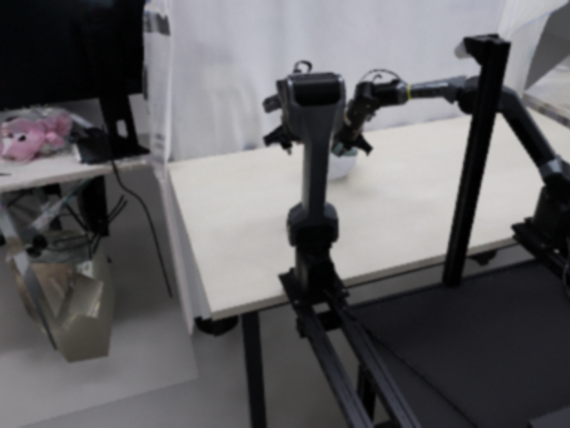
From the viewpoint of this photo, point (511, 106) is 109.1 centimetres away.
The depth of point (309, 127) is 82.5 centimetres.
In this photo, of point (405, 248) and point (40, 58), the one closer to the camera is point (405, 248).
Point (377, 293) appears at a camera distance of 220.1 centimetres.
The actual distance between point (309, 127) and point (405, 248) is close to 54.4 centimetres.
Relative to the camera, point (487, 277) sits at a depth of 115.1 centimetres.
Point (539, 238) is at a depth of 119.8 centimetres.
